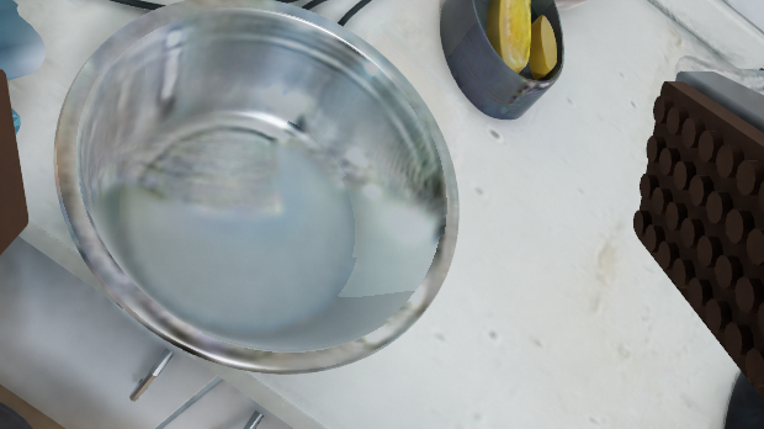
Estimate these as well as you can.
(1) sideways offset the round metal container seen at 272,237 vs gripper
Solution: Left: 5.0 cm
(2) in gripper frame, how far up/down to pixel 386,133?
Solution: Down: 14.0 cm
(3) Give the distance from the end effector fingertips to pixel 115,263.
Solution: 29.7 cm
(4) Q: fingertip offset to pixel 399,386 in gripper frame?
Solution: Right: 3.6 cm; down: 29.0 cm; forward: 30.7 cm
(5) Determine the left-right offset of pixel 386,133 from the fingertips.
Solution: Right: 2.8 cm
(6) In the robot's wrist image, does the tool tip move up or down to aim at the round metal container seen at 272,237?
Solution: Down
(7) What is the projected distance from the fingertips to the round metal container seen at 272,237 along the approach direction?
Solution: 35.4 cm
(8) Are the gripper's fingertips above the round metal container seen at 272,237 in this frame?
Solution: Yes
